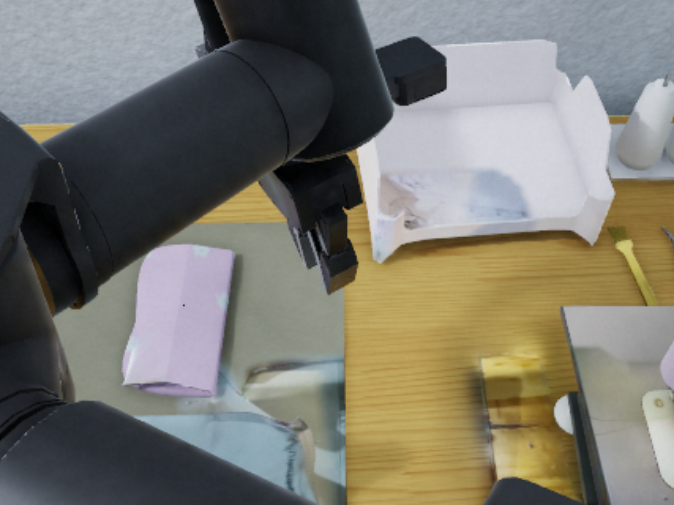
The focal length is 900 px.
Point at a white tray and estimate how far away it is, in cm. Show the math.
Pixel: (515, 152)
Endpoints: (358, 158), (610, 136)
Size in the image = √((610 - 358)² + (158 - 136)²) = 253 px
Physical size ≈ 26.2 cm
Distance from the camera = focal length × physical size / size in the image = 900 × 26.2 / 253 = 93.2 cm
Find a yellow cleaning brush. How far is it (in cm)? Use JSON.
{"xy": [649, 299], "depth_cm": 93.0}
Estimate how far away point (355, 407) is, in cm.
84.3
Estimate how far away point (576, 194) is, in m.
0.98
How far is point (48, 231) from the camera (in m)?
0.41
